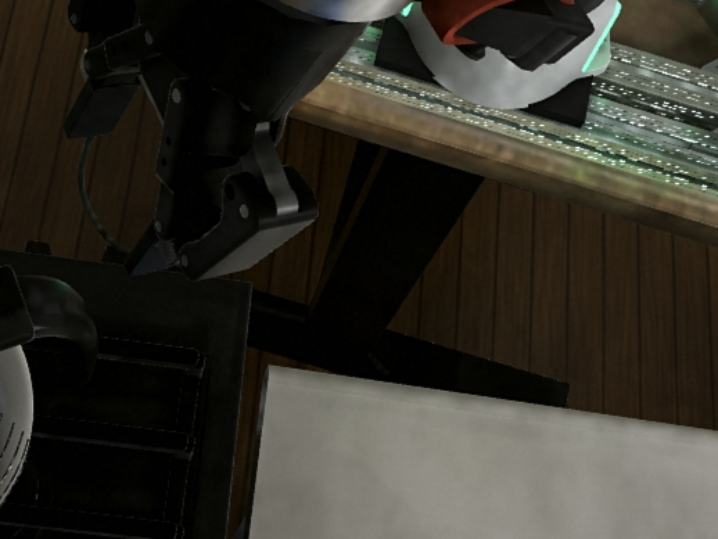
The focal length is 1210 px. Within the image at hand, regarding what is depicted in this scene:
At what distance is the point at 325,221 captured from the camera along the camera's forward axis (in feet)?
5.88

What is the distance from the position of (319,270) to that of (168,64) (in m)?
1.33

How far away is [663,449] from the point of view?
0.77 meters

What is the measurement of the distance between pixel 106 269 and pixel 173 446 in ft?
0.42

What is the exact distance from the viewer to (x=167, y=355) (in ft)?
2.24

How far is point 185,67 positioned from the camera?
386 millimetres

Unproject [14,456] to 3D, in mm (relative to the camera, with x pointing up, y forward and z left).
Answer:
(-91, 580, 167)

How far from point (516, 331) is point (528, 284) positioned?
0.261 feet

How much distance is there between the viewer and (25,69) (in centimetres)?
179.1

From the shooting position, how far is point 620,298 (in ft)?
6.03

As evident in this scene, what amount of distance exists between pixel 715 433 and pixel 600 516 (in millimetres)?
101

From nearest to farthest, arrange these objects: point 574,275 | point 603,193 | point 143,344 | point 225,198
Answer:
1. point 225,198
2. point 143,344
3. point 603,193
4. point 574,275

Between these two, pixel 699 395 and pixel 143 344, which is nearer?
pixel 143 344

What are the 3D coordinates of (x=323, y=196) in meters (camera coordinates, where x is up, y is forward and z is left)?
(0.110, 1.807, 0.053)

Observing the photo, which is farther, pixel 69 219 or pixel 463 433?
pixel 69 219

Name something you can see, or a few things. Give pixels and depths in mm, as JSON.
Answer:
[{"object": "stove grates", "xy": [104, 431], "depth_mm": 660}]

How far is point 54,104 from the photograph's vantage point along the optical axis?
177.8 cm

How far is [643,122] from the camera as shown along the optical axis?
0.97 metres
